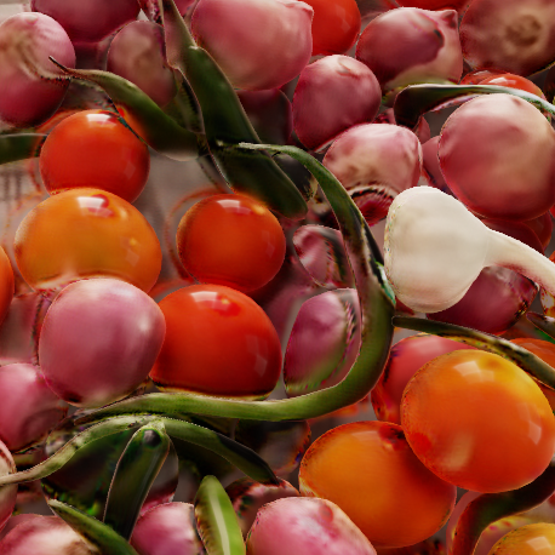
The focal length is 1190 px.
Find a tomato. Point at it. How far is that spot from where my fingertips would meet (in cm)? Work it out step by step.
Where the fingertips would meet: pixel (135, 485), depth ≈ 11.1 cm
Tomato: pixel (456, 405), depth ≈ 33.9 cm
Forward = object depth - fingertip depth = 33.9 - 11.1 = 22.8 cm
Right of the fingertips ≈ 9.6 cm
Down from the fingertips ≈ 2.0 cm
Distance = sqrt(forward^2 + right^2 + down^2) = sqrt(22.8^2 + 9.6^2 + 2.0^2) = 24.8 cm
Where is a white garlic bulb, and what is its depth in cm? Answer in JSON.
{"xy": [429, 279], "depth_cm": 35.1}
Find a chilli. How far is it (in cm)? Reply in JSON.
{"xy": [430, 326], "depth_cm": 36.8}
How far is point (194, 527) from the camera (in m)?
0.354
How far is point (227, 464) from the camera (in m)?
0.407
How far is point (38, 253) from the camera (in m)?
0.400
